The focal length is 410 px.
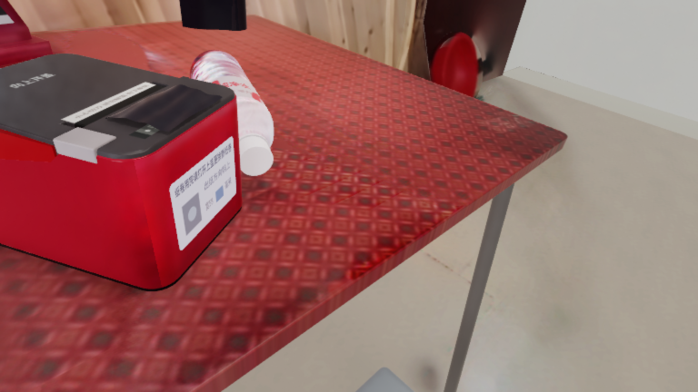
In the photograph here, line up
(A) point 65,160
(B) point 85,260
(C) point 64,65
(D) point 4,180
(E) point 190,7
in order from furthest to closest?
1. (E) point 190,7
2. (C) point 64,65
3. (B) point 85,260
4. (D) point 4,180
5. (A) point 65,160

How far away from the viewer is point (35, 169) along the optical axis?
228mm

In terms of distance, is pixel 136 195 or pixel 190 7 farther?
pixel 190 7

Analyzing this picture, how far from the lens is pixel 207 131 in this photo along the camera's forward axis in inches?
10.34

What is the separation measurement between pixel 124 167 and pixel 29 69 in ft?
0.488

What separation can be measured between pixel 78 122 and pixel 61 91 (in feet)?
0.162

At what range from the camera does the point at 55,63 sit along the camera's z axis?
11.80 inches

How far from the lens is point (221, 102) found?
27.3 centimetres

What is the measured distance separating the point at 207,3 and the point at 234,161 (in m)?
0.233

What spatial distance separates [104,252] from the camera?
0.252 meters

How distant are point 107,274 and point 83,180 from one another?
7.3 cm

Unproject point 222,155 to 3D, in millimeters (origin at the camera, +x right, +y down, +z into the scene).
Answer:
(-89, -28, 288)

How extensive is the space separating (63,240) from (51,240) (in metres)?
0.011

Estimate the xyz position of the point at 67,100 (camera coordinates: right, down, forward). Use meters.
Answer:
(-0.173, -0.059, 0.254)

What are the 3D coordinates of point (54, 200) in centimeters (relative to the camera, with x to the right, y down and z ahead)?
(-17.0, 0.2, 23.8)

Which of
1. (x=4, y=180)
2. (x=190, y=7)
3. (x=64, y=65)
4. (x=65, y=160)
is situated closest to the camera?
(x=65, y=160)

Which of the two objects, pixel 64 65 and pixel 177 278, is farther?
pixel 64 65

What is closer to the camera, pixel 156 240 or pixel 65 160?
pixel 65 160

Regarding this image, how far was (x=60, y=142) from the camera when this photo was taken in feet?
0.691

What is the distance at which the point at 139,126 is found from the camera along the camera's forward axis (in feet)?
0.766

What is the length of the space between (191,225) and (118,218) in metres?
0.047

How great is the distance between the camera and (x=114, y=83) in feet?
0.929

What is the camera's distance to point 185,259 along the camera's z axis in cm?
27.4
